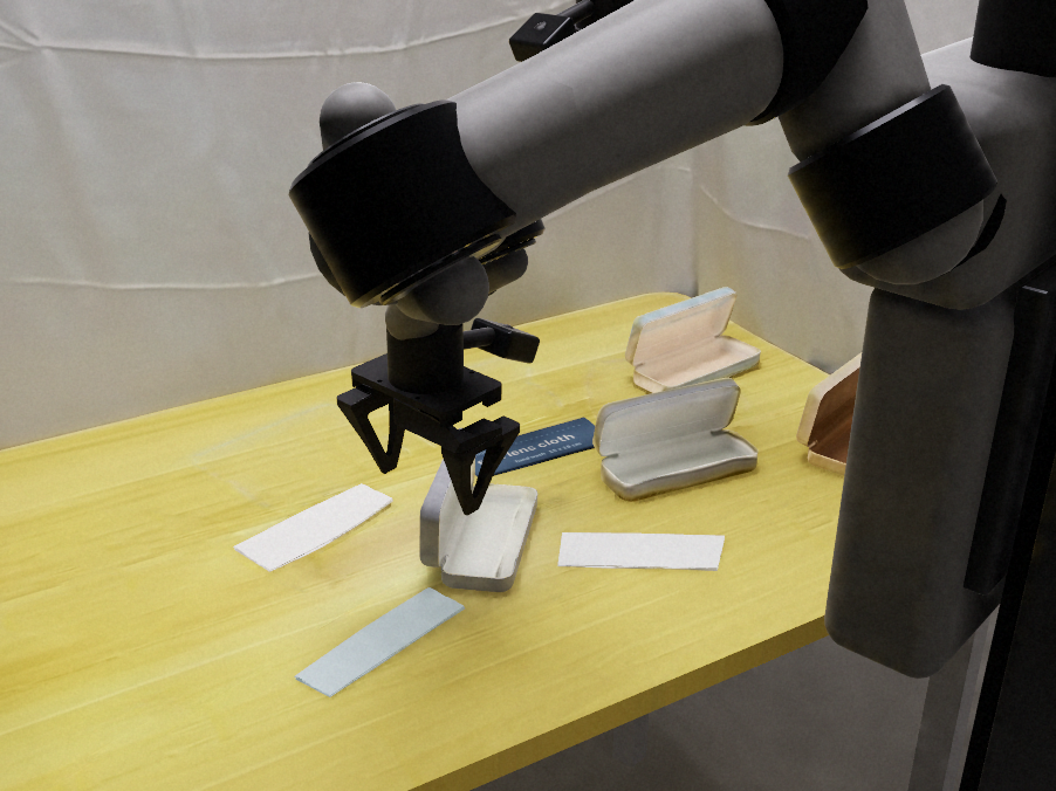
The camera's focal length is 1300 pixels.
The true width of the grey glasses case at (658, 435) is 0.10 m.
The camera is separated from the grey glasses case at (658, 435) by 1.33 m.
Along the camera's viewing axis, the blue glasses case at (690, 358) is 1.55 m out.
